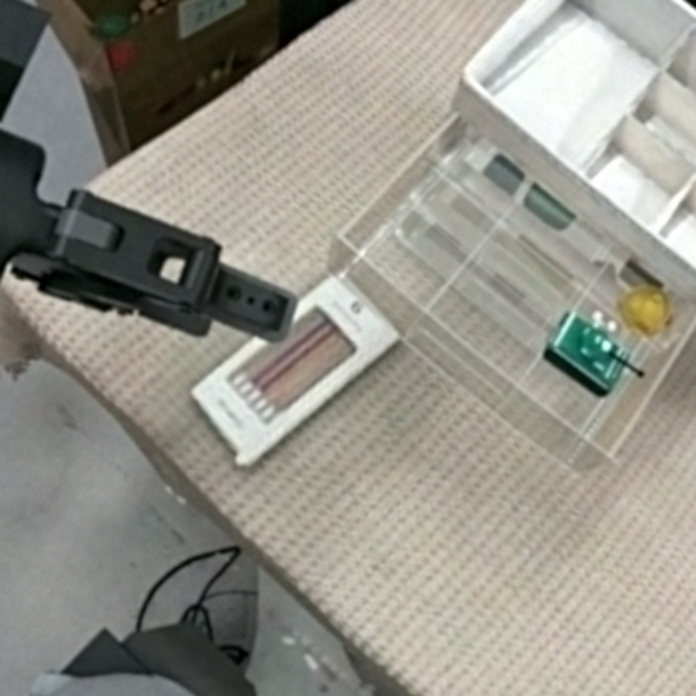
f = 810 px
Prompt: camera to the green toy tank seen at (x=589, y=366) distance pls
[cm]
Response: That's 48.0 centimetres.

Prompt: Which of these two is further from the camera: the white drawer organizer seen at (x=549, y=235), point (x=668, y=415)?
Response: Farther: point (x=668, y=415)

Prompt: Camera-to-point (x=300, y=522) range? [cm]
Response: Depth: 57.3 centimetres.

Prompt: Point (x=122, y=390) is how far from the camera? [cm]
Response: The camera is 58.8 centimetres from point (x=122, y=390).

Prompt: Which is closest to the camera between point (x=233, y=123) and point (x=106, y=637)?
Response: point (x=106, y=637)

